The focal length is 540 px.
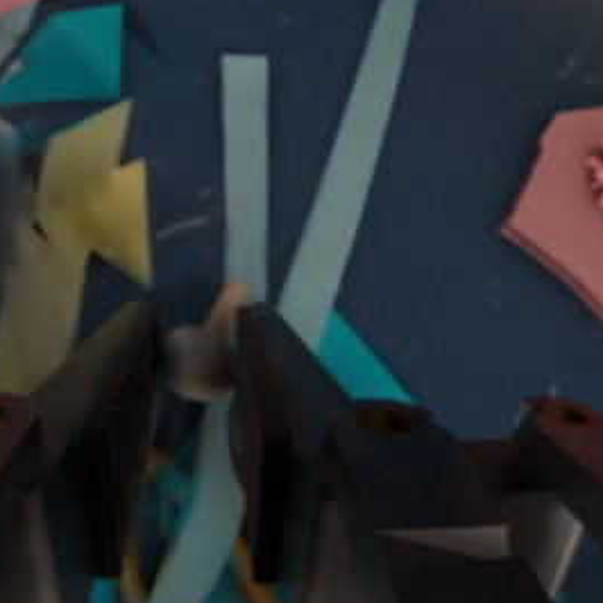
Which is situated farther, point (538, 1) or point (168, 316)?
point (538, 1)

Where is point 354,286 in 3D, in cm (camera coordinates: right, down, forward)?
(1.9, -0.5, 18.9)

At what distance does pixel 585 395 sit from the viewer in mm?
188

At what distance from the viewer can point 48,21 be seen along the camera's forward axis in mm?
209

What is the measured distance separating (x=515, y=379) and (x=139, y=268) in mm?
142

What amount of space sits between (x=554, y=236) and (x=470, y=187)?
0.126 ft

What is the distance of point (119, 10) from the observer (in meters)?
0.213

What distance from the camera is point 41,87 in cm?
19.7

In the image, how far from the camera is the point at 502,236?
0.201m

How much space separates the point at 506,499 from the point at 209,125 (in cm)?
18.8

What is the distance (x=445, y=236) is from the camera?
0.198 metres

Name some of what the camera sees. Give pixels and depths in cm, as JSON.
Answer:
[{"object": "light blue paper strip", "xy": [347, 182], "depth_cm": 19.7}, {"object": "disc-headed stick", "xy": [205, 375], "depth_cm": 10.7}]

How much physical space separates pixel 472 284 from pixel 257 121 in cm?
10.1

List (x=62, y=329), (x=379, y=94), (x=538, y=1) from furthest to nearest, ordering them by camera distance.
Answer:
(x=538, y=1), (x=379, y=94), (x=62, y=329)

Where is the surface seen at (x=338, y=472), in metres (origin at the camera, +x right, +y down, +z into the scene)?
(0.003, 0.012, 0.038)

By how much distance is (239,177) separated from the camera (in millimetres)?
194

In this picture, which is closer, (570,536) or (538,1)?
(570,536)

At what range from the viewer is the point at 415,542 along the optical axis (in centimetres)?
2.8
